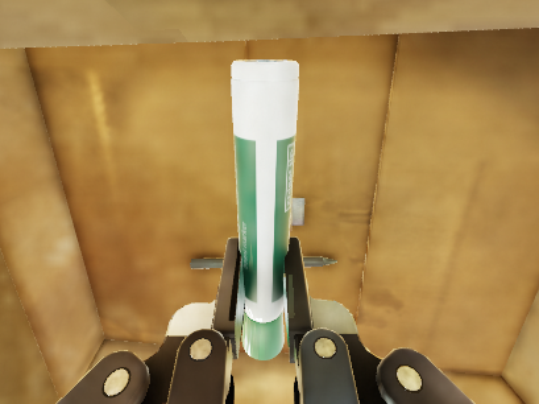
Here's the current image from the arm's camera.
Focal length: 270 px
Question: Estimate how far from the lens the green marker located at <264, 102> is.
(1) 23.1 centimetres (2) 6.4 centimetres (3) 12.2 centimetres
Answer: (2) 6.4 centimetres

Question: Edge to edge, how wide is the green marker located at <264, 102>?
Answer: 1.7 centimetres.

